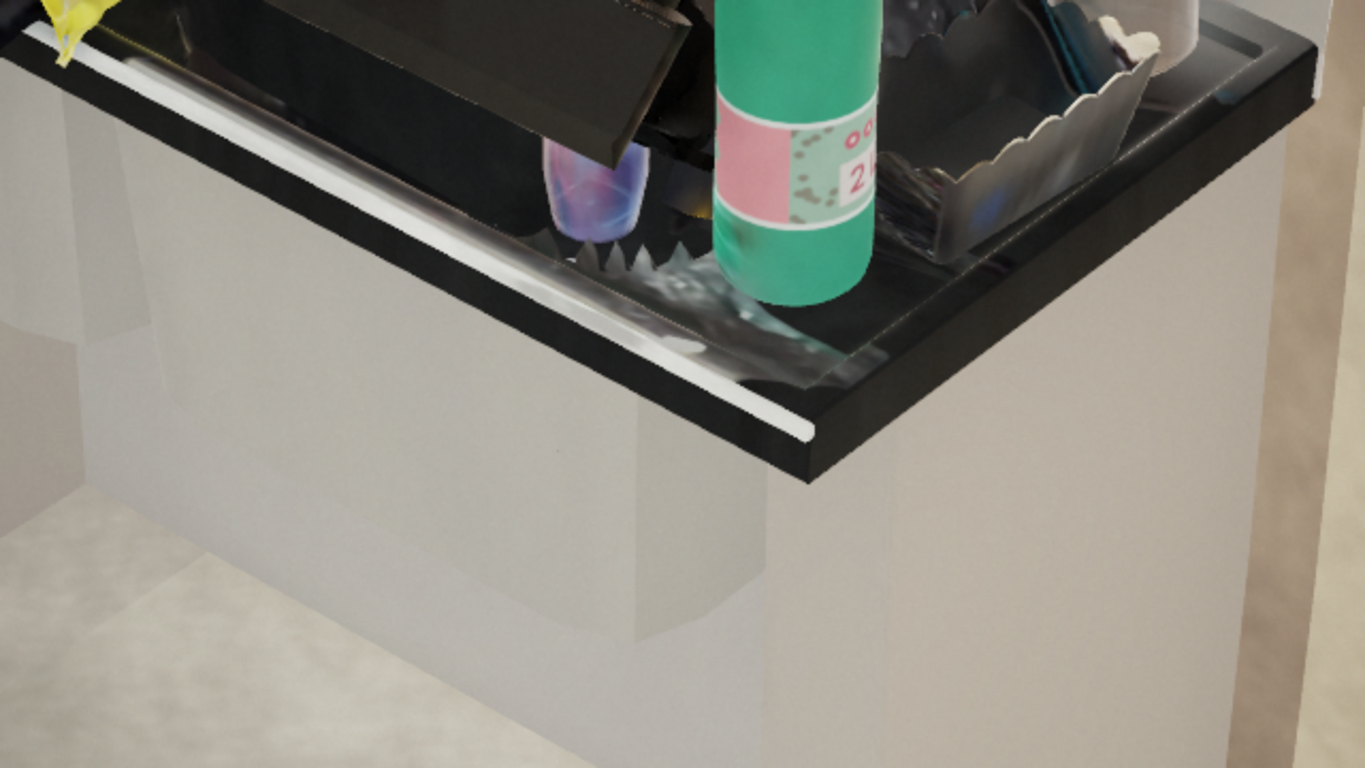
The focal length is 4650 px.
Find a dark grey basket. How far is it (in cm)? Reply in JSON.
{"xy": [956, 156], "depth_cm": 262.9}
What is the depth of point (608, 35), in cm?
235.6
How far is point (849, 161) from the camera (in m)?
2.46
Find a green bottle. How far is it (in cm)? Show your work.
Position in the image: (777, 193)
Opposite edges: (714, 151), (874, 153)
Apparent size = sqrt((874 - 714)**2 + (153 - 151)**2) = 160 px
True size ~ 8.5 cm
Depth = focal length * true size / apparent size = 4650 * 8.5 / 160 = 247.0 cm
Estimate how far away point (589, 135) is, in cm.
237.7
